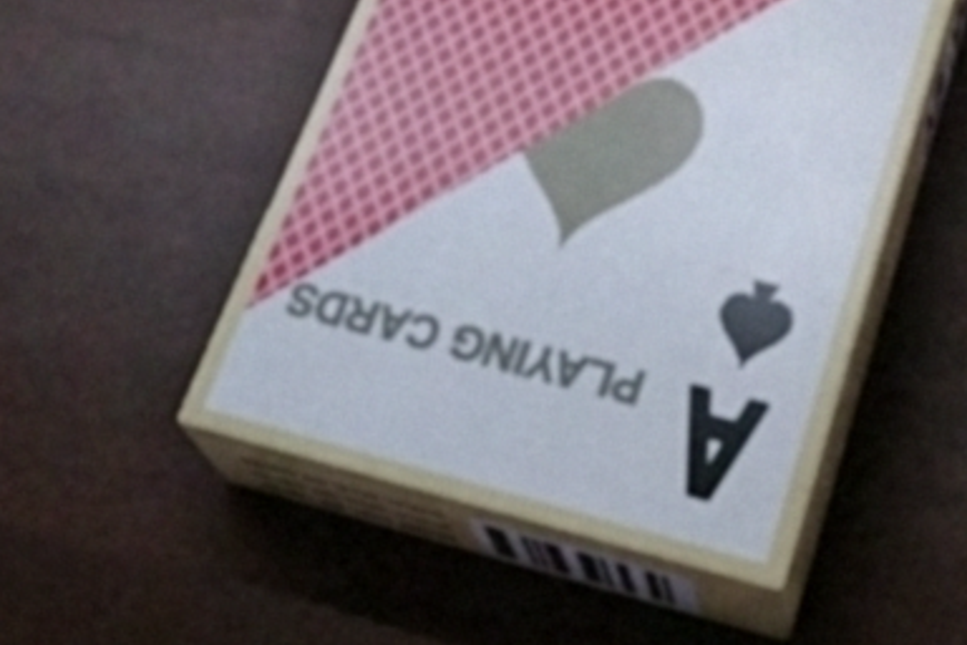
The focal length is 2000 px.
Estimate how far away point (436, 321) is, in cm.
20.7
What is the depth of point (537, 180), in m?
0.21
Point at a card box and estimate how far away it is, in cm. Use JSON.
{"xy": [454, 318], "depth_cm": 20.7}
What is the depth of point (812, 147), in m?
0.21
